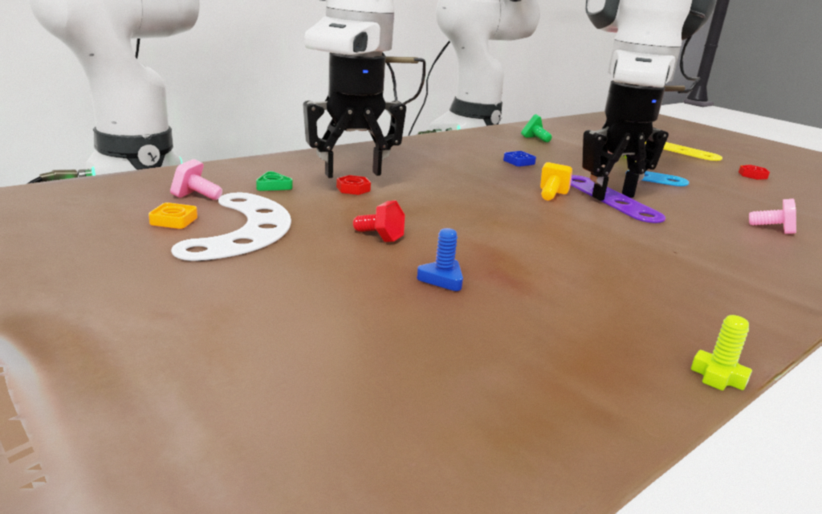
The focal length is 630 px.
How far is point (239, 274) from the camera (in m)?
0.646
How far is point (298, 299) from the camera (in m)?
0.609
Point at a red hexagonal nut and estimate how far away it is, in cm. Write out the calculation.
Location: (350, 181)
Edge pixels: (336, 183), (370, 186)
Apparent span = √((370 − 336)² + (186 − 183)²) = 34 px
Real span ≈ 5.0 cm
Distance from the camera = focal length × real span ÷ apparent span = 630 × 5.0 ÷ 34 = 92.6 cm
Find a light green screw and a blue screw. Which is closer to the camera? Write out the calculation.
Light green screw: at (723, 362), depth ≈ 52.5 cm
Blue screw: at (441, 275), depth ≈ 64.7 cm
Comparison: 52.5 < 64.7
Answer: light green screw
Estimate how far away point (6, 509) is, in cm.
36.0
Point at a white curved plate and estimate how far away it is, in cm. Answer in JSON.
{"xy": [279, 219], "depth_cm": 77.7}
